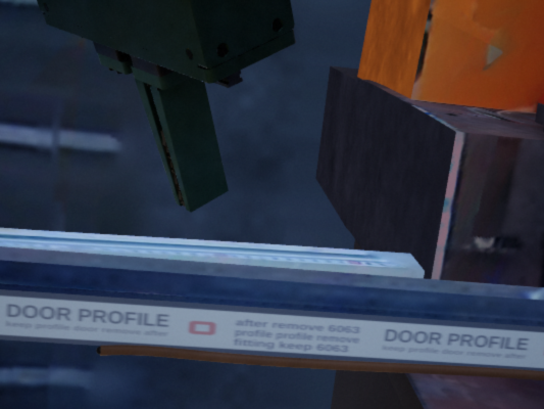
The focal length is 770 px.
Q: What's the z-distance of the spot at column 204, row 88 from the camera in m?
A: about 0.363 meters
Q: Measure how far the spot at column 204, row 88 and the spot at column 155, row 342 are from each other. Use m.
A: about 0.179 meters
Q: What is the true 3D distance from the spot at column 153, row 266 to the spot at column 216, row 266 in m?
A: about 0.040 meters
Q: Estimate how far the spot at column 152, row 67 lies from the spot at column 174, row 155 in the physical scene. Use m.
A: about 0.055 meters
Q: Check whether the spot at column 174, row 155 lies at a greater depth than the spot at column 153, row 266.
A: no
